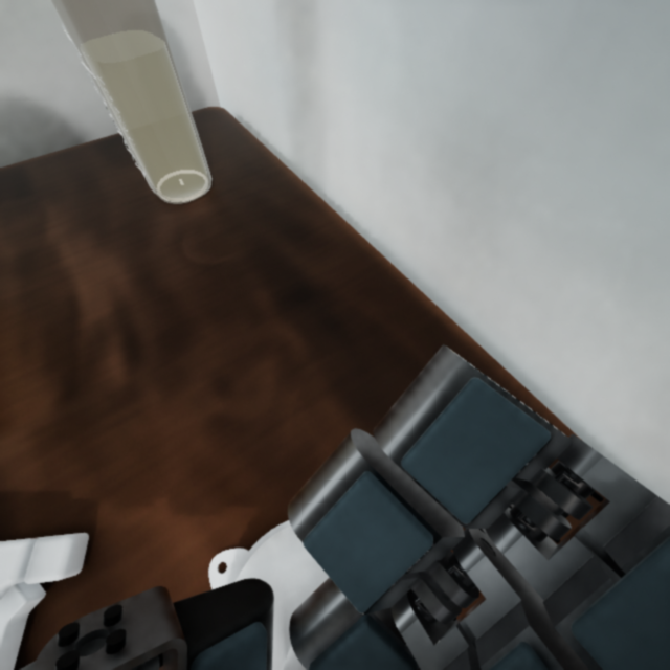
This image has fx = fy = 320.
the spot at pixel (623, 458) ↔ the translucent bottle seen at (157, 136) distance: 0.36 m
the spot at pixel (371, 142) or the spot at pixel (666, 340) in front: The spot at pixel (666, 340)
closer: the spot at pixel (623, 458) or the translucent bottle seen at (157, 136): The spot at pixel (623, 458)
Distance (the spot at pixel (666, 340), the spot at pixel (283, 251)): 0.22 m
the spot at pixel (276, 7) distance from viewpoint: 0.23 m
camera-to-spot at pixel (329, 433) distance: 0.18 m
